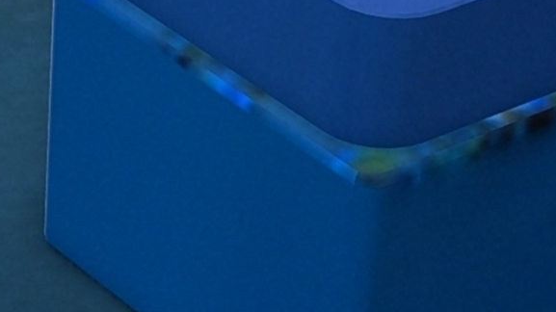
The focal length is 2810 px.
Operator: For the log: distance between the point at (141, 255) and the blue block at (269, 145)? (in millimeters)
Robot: About 37 millimetres apart.
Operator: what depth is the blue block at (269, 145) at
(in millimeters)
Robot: I'd say 340 millimetres.
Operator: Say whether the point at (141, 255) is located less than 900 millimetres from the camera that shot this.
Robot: yes
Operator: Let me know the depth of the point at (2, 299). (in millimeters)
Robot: About 375 millimetres from the camera.
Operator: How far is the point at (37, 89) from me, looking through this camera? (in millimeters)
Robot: The camera is 423 millimetres from the point at (37, 89).
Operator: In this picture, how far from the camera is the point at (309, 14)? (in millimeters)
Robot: The depth is 330 millimetres.
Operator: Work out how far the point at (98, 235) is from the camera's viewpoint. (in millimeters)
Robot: The depth is 376 millimetres.
